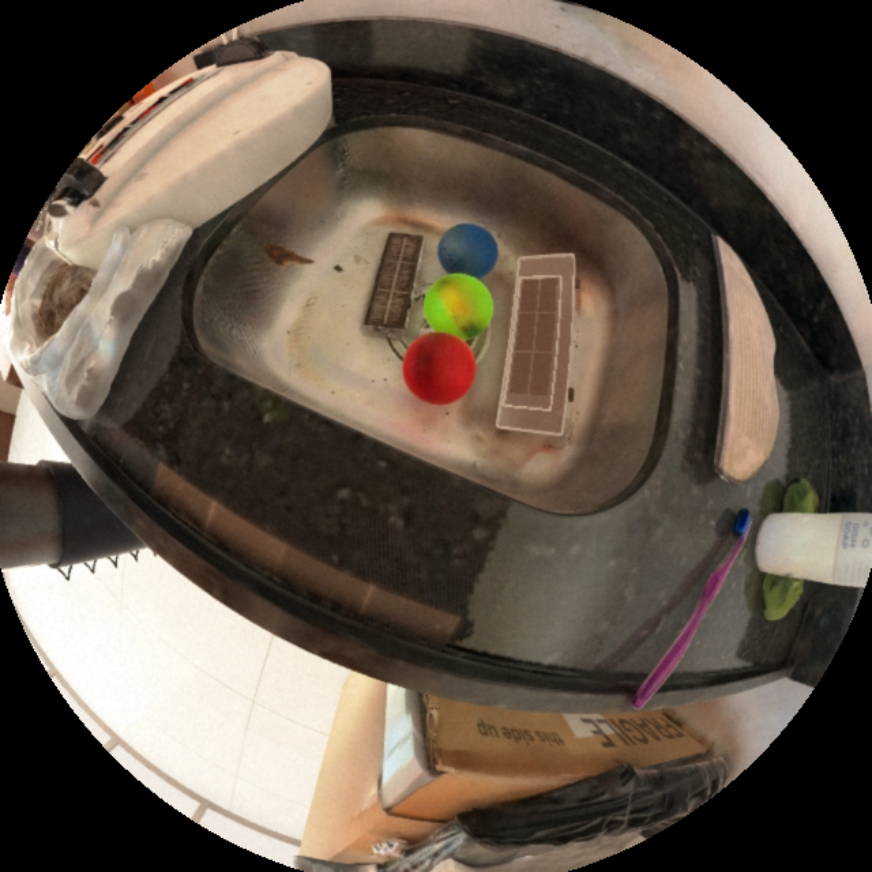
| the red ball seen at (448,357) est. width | 67 mm. |
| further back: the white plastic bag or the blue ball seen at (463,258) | The blue ball. |
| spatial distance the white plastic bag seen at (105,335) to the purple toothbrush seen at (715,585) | 470 mm. |
